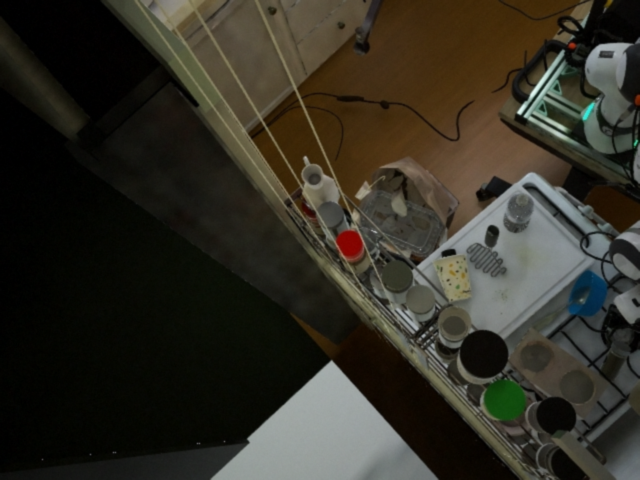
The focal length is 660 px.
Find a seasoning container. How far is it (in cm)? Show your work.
Position in the image: (486, 352)
Opposite edges: (464, 339), (498, 374)
Size in the image = √((498 − 464)² + (374 − 339)²) = 49 px
True size ≈ 6.2 cm
Depth = focal length × true size ÷ size in the image = 660 × 6.2 ÷ 49 = 83.5 cm
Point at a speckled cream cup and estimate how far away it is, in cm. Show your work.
Position in the image: (460, 287)
Opposite edges: (448, 256), (458, 300)
Size in the image = √((458 − 448)² + (300 − 256)²) = 45 px
True size ≈ 11.5 cm
Depth = focal length × true size ÷ size in the image = 660 × 11.5 ÷ 45 = 168.7 cm
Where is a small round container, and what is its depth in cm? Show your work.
Position in the image: (449, 321)
Opposite edges: (438, 327), (471, 327)
Size in the image = 471 − 438 = 33 px
True size ≈ 4.5 cm
Depth = focal length × true size ÷ size in the image = 660 × 4.5 ÷ 33 = 90.0 cm
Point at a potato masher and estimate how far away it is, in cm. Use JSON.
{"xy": [491, 243], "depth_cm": 152.2}
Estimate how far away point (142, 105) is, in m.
0.782
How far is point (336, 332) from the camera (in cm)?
250.5
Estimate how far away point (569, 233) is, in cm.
172.2
